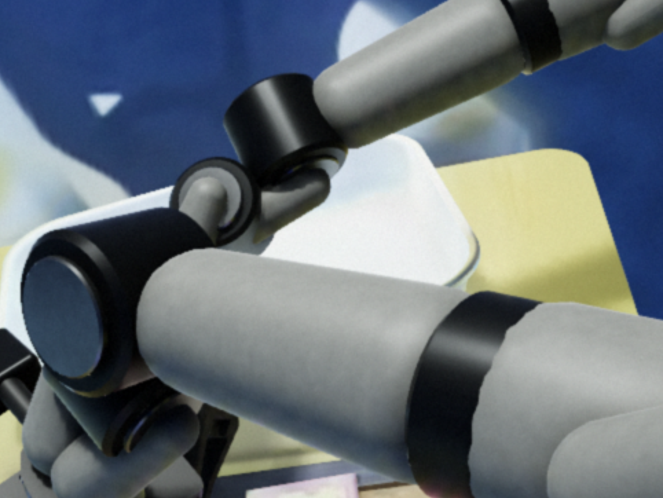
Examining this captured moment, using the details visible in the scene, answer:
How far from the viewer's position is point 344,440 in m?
0.311

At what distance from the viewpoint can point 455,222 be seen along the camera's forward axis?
792 mm

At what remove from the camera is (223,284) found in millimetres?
347

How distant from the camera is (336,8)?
898 mm

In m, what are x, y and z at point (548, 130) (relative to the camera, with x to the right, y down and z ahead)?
(0.191, -0.104, 0.968)

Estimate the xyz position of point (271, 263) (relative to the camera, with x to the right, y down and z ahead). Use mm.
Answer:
(-20, 5, 351)

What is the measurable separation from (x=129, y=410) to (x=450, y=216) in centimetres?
42.9

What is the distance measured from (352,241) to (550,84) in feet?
0.732

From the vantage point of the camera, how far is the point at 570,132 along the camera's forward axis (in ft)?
3.182

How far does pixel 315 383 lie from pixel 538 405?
0.072 metres

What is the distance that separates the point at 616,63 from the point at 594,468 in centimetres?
74.8

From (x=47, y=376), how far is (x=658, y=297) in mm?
769

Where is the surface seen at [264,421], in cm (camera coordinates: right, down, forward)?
(-2.2, 5.6, 33.8)

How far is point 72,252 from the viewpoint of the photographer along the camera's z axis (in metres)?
0.374

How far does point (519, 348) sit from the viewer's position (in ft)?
0.911

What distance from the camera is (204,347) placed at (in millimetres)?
342

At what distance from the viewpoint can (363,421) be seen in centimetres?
30.1
